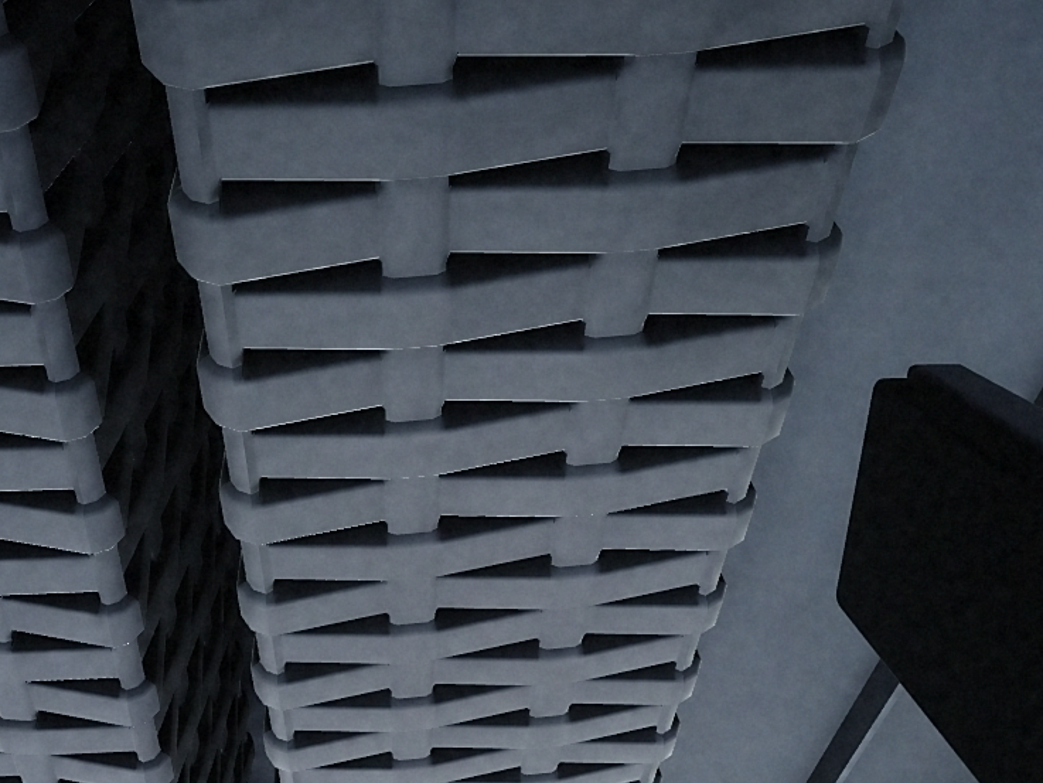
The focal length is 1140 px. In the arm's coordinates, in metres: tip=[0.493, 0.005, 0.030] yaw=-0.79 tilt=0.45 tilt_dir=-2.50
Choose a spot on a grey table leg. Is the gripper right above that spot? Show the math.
Grey table leg: at (558, 72)
Where the gripper would land: (362, 331)
Offset right in the picture ≈ 0.015 m
Offset up in the picture ≈ 0.023 m
Picture right, in the arm's axes = (cos(yaw), sin(yaw)) = (cos(-0.79), sin(-0.79)) = (0.704, -0.710)
Picture up, in the arm's axes = (-sin(yaw), cos(yaw)) = (0.710, 0.704)
Move = offset right × picture right + offset up × picture up = 0.015 × (0.704, -0.710) + 0.023 × (0.710, 0.704) = (0.027, 0.006) m
Target = tip + move = (0.493, 0.005) + (0.027, 0.006) = (0.520, 0.011) m
Distance to move = √(0.027² + 0.006²) = 0.028 m
Lined up (within 0.02 m)? 0.028 ≥ 0.02, so no
